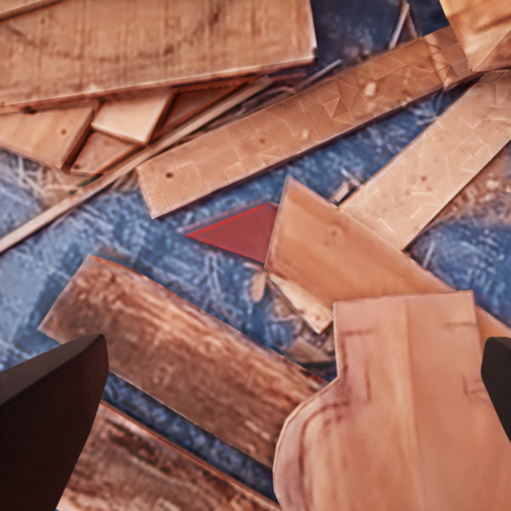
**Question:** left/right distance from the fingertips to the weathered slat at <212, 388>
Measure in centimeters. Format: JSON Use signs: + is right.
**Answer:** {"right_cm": -3.3}

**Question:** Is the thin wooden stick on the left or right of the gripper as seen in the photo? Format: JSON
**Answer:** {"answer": "left"}

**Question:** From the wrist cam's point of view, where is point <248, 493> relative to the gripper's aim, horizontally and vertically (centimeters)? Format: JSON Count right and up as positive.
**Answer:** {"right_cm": -1.4, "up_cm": -13.5}

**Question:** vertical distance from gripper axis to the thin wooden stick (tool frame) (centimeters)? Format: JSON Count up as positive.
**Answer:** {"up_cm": 3.9}

